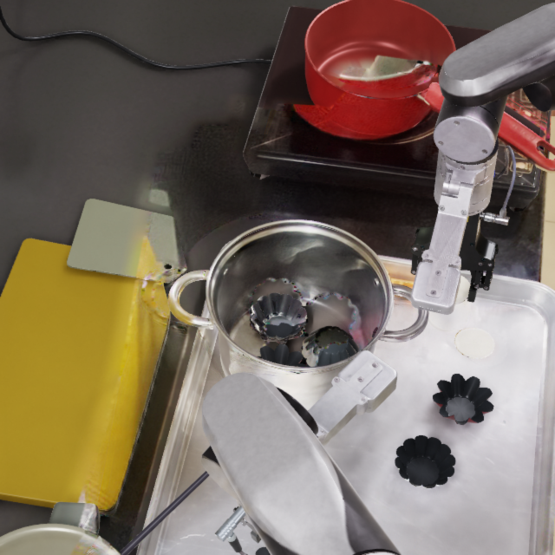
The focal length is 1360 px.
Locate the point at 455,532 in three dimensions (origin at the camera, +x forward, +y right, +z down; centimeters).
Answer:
(140.6, 18.5, 26.4)

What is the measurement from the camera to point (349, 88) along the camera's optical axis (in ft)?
5.658

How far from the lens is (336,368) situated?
141.5 centimetres

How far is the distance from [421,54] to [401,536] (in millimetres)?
663

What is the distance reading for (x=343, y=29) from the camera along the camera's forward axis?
5.750 feet

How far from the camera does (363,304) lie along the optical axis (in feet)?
5.014

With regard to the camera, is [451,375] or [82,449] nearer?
[82,449]

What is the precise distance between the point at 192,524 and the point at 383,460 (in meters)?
0.217

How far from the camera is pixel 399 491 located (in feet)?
4.702

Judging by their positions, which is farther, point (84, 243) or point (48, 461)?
point (84, 243)

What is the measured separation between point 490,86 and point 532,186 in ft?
1.438

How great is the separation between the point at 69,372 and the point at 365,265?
13.65 inches

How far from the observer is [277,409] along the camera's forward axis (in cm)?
101.9

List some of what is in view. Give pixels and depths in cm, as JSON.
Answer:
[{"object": "scraper", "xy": [144, 247], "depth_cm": 161.5}, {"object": "flower mold", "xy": [277, 326], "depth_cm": 155.0}, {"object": "cream dough wrapper", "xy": [470, 341], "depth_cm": 155.8}]

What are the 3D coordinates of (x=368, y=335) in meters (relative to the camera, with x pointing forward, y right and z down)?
(1.532, 0.103, 0.065)

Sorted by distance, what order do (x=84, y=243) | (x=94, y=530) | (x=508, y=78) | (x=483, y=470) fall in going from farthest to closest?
(x=84, y=243)
(x=483, y=470)
(x=94, y=530)
(x=508, y=78)

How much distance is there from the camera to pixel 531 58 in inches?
48.11

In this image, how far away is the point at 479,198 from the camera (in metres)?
1.340
